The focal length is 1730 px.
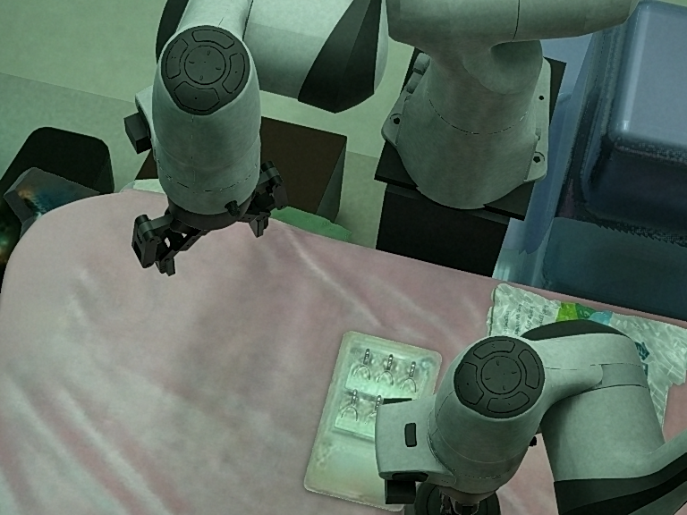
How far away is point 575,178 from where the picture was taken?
204.5 cm

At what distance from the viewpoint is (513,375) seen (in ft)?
4.465

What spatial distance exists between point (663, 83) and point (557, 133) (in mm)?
386

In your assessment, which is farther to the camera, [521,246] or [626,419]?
[521,246]

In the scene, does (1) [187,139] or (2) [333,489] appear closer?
(1) [187,139]

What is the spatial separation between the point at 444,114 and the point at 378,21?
366 millimetres

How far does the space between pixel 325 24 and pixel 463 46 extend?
24.6cm

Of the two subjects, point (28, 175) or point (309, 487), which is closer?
point (309, 487)

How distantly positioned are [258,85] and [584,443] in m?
0.393

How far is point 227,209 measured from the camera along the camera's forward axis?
57.80 inches

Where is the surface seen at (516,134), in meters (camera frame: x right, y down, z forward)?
(0.180, -0.128, 1.797)

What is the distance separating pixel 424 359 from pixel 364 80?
481mm

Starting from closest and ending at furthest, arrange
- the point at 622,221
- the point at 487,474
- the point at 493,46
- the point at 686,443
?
the point at 686,443 → the point at 487,474 → the point at 493,46 → the point at 622,221

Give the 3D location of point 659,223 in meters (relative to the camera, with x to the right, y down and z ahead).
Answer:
(0.373, -0.041, 2.037)

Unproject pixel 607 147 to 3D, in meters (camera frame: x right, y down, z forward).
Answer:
(0.294, -0.123, 1.922)

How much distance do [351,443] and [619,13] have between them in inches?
20.16

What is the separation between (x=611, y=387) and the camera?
1.395 m

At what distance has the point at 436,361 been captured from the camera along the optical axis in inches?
71.07

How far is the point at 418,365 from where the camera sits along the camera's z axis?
179.8 cm

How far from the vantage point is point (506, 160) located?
182.7cm

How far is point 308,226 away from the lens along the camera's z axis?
230.9cm

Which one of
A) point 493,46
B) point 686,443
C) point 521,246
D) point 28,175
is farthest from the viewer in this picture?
point 28,175

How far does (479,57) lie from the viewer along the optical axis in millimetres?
1629
